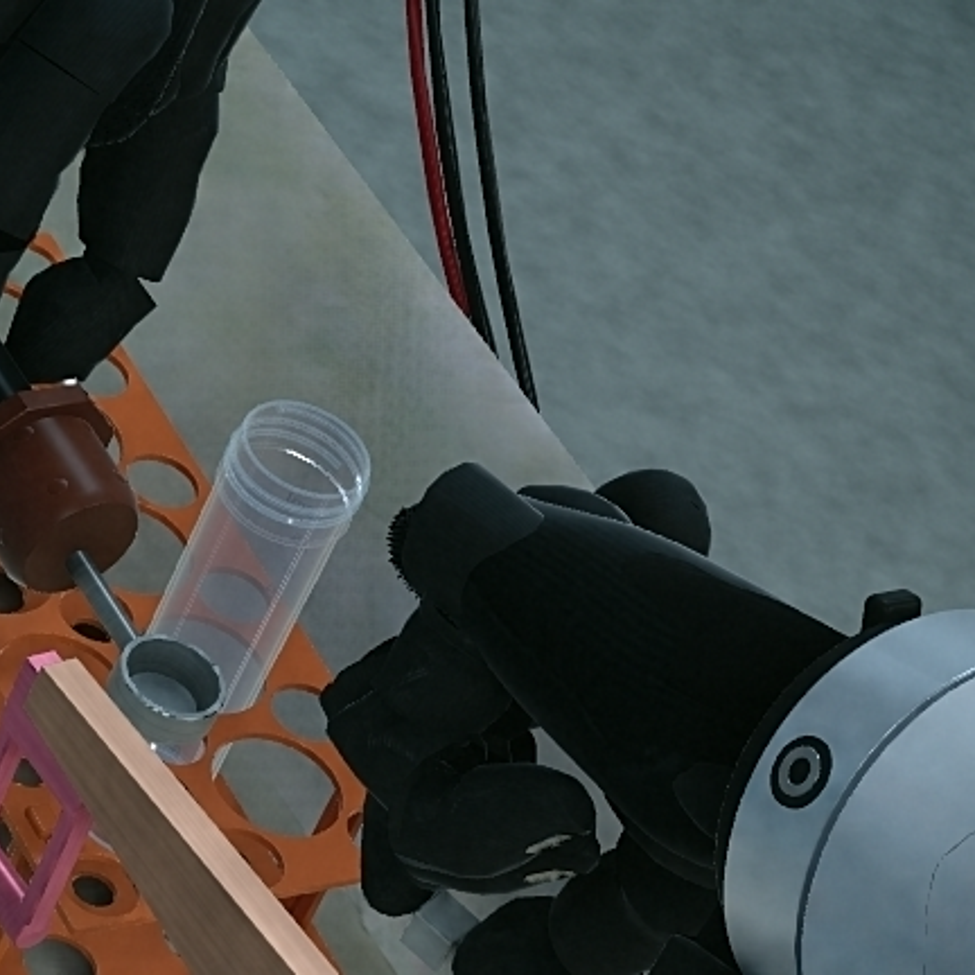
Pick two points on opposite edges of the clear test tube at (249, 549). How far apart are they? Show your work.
Actual size ≈ 2.9 cm
Edges: (196, 523), (315, 583)
Size in the image = √((315 − 196)² + (583 − 523)²) = 133 px
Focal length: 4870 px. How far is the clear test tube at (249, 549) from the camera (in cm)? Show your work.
Distance = focal length × actual size / size in the image = 4870 × 2.9 / 133 = 106.2 cm
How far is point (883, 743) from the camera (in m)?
0.80
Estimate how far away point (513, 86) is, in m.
2.73
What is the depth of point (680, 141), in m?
2.75
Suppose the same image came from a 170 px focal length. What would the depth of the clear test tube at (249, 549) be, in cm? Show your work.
Distance = focal length × actual size / size in the image = 170 × 2.9 / 133 = 3.7 cm
